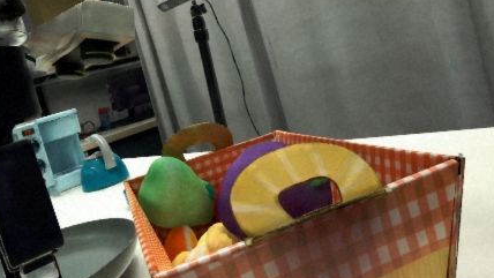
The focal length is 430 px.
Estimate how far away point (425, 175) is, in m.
0.225
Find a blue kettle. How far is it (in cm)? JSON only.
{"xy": [106, 170], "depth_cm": 102.0}
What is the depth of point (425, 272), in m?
0.237
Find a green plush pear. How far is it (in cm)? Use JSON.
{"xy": [184, 197], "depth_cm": 38.4}
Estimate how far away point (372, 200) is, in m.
0.219
